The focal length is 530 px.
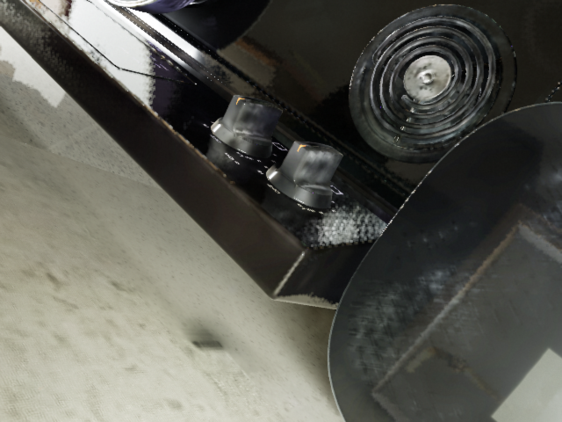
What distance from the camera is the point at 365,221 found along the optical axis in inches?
16.45

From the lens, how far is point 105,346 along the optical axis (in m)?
0.30

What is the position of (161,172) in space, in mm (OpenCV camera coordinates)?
(-88, -28, 393)

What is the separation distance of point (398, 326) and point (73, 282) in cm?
20.6

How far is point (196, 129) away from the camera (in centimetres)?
42.2

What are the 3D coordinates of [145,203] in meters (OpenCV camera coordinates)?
(-0.145, -0.008, 0.570)

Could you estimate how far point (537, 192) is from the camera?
1.025ft

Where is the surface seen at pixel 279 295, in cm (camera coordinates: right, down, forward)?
(-0.1, 5.3, 33.0)

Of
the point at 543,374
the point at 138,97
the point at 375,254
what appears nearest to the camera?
the point at 543,374

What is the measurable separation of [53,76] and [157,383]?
1.032 ft

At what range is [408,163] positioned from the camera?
60.7 cm

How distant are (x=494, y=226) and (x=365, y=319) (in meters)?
0.10

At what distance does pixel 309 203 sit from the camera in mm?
387

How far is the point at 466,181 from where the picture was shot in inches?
13.09

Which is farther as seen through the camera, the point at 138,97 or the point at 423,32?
the point at 423,32

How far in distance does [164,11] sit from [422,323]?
0.66 metres

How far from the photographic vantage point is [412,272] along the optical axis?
33.4 cm

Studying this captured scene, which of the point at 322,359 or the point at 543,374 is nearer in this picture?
the point at 543,374

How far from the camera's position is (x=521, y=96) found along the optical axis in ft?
1.84

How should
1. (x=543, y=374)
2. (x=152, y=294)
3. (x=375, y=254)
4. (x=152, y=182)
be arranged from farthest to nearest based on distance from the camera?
(x=152, y=182) > (x=152, y=294) > (x=375, y=254) > (x=543, y=374)

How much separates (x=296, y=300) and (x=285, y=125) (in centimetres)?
37.4

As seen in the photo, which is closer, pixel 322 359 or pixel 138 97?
pixel 138 97

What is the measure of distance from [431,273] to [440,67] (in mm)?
346
